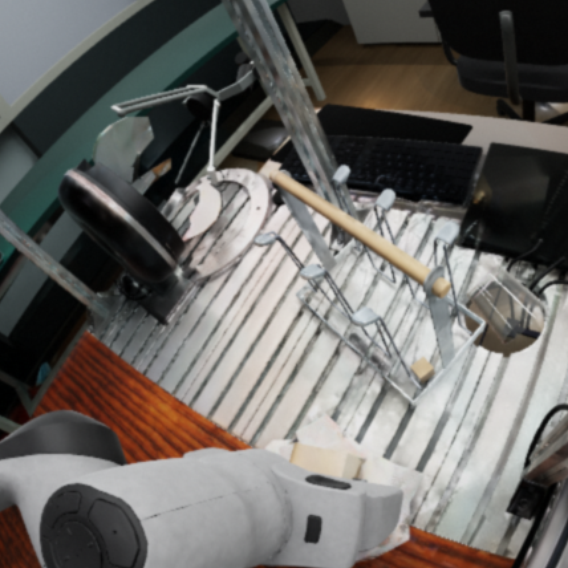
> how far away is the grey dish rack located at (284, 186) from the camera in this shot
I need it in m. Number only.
0.424
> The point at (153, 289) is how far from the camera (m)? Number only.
0.707
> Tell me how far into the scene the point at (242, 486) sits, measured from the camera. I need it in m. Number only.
0.232
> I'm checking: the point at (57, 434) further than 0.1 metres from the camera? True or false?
True
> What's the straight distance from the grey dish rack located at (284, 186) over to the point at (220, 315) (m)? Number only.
0.280
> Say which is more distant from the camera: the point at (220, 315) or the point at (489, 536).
point at (220, 315)
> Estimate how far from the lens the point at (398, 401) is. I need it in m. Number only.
0.451
